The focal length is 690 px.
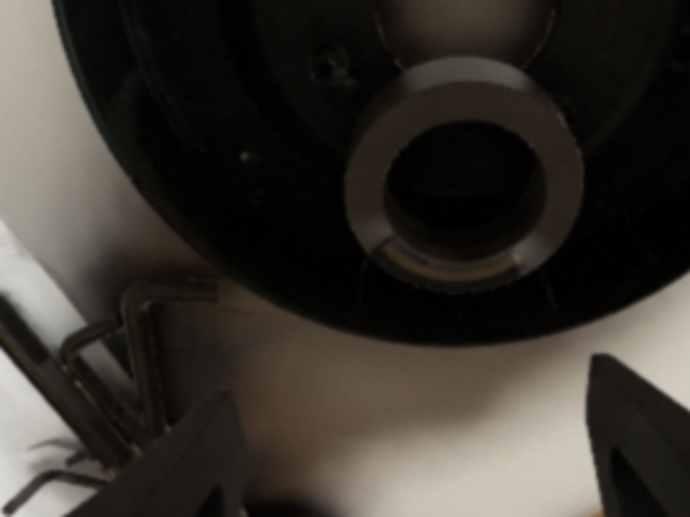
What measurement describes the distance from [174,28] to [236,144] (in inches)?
1.14

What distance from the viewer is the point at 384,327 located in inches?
6.62

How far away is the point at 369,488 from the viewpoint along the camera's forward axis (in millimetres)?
239

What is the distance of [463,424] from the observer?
0.22m

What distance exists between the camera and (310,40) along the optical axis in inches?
5.87

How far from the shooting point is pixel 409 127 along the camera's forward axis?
14.0 cm

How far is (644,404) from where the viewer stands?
85 millimetres

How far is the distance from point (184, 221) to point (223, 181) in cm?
2.3

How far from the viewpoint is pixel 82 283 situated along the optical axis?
0.20m

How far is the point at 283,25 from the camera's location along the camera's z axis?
148 millimetres

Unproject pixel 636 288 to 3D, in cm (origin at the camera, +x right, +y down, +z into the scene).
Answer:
(7.0, 0.7, 15.7)

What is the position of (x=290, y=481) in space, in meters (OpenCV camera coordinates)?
(-0.017, 0.076, 0.238)

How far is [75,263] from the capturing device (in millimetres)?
196

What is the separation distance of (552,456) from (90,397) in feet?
0.49

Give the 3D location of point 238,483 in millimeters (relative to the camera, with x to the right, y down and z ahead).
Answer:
(-16, 37, 115)
